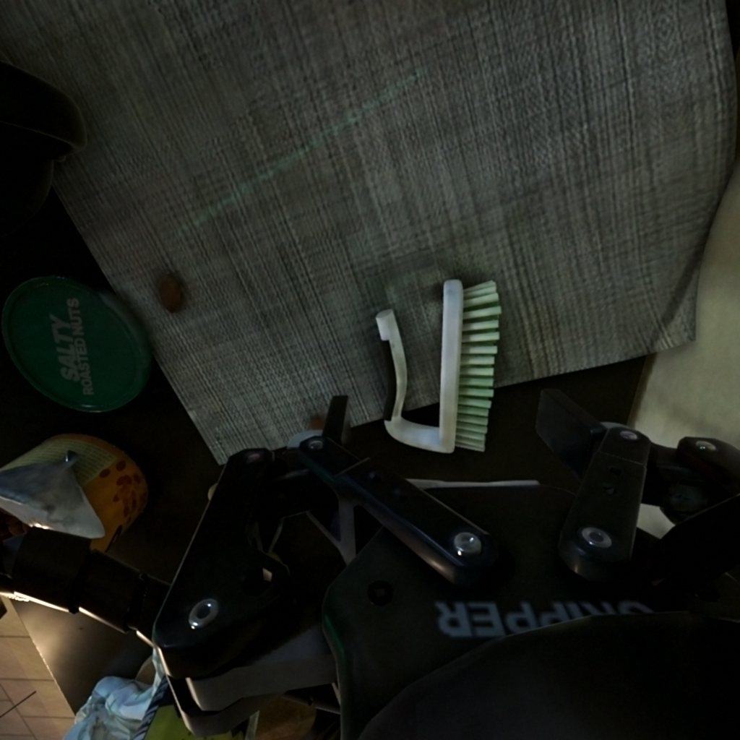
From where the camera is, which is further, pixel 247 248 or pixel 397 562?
pixel 247 248

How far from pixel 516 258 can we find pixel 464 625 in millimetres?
185

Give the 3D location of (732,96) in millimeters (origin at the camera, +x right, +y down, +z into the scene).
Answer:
(169, -127, 162)

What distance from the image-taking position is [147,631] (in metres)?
0.083

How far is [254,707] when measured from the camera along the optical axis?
0.224ft

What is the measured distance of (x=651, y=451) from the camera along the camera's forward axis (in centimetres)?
11.1

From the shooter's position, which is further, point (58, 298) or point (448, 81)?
point (58, 298)

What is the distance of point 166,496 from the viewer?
10.47 inches

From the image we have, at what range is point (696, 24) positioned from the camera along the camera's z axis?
15.7 cm

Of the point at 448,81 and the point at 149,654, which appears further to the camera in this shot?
the point at 149,654

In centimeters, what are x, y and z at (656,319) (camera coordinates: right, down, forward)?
(16.2, -2.8, 19.7)

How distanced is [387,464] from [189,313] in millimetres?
165

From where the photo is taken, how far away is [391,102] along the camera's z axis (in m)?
0.171

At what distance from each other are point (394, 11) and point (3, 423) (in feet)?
1.141

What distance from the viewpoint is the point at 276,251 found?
198 mm

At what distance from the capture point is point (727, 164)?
17.3 centimetres

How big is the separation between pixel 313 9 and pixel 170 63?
73mm
